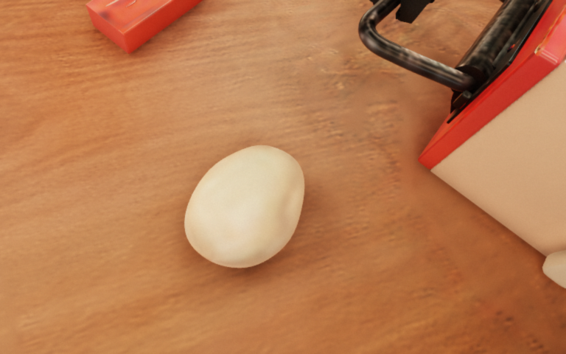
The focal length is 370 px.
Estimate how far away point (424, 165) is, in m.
0.199
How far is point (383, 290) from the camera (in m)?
0.170
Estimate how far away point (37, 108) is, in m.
0.179
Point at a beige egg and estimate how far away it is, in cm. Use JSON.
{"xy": [222, 219], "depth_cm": 13.7}
